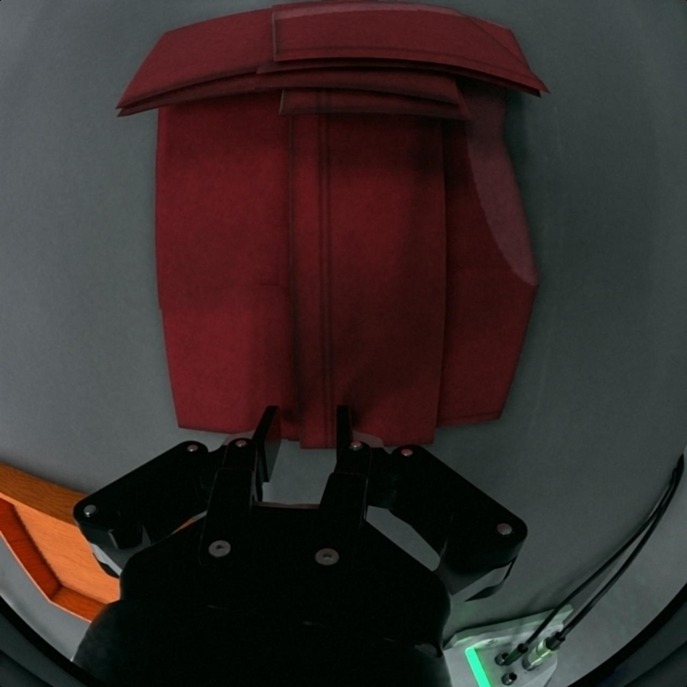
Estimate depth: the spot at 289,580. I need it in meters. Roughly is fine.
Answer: 0.06 m
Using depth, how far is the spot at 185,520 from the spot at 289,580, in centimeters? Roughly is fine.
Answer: 6 cm
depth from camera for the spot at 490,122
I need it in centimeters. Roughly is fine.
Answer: 14 cm
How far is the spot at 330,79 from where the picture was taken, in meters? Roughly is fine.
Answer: 0.10 m
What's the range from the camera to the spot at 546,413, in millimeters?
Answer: 197 mm
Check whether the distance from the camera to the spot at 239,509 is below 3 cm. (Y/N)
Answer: N
